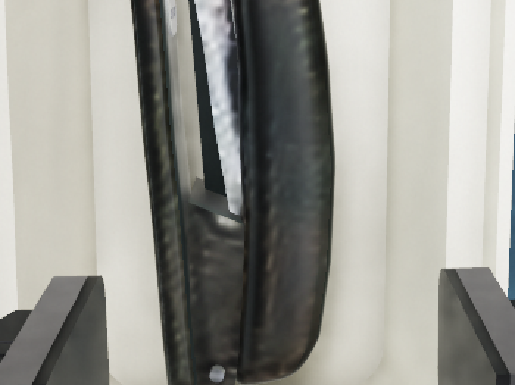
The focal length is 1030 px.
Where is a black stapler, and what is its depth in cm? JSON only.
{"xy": [267, 249], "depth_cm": 25.5}
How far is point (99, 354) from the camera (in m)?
0.15
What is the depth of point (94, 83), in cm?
27.9
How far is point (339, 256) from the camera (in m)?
0.29
